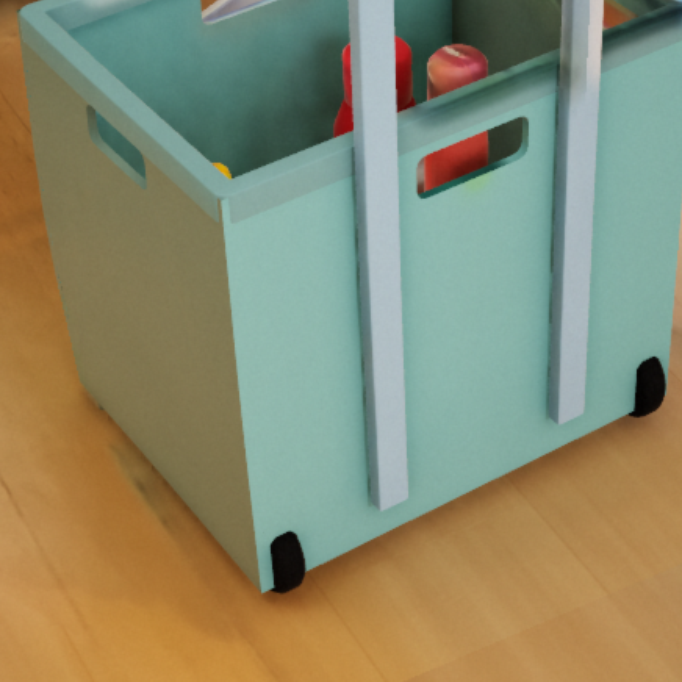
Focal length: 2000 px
[INFO] the spot at (258, 194) vs the spot at (592, 416) nearer camera: The spot at (258, 194).
[INFO] camera-to-green crate at pixel (323, 272) distance: 1.32 metres.
[INFO] the spot at (592, 416) distance from the green crate at pixel (323, 272): 0.34 metres.
[INFO] depth of the spot at (369, 262): 1.32 metres.
